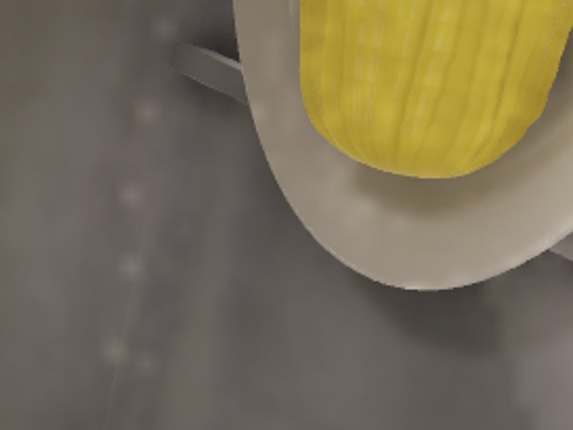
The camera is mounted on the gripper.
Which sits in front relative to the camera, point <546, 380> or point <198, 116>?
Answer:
point <546, 380>
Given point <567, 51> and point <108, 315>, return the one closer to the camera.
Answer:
point <567, 51>
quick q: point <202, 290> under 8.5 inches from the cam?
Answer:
Nope
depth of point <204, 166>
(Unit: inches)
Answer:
12.9
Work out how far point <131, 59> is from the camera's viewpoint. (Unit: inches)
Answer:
12.9
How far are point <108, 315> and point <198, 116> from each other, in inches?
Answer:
2.0
